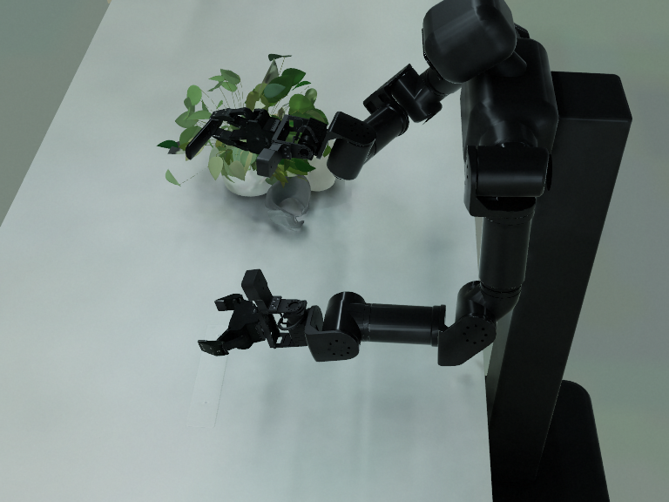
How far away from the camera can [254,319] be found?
198.0cm

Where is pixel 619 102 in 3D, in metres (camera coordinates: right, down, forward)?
(0.529, -0.276, 1.870)

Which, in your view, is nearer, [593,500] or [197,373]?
[197,373]

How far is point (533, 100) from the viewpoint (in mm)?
1781

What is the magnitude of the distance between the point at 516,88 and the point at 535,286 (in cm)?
48.8

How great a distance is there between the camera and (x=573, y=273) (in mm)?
2086

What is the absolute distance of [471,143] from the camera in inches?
72.09

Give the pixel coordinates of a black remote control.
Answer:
[211, 128]

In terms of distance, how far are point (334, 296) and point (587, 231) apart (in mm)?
523

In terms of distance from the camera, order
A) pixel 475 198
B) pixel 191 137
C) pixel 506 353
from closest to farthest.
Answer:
pixel 475 198 → pixel 506 353 → pixel 191 137

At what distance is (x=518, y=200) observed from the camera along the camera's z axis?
175.9 centimetres

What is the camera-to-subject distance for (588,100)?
6.140 ft

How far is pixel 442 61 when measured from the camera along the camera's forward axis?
5.840 feet

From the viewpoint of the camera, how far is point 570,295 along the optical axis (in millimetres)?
2127

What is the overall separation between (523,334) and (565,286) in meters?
0.165

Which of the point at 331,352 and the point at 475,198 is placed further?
the point at 331,352

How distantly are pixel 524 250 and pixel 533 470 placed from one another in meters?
0.942

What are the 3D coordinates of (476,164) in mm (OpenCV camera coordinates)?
(242, -147, 1712)
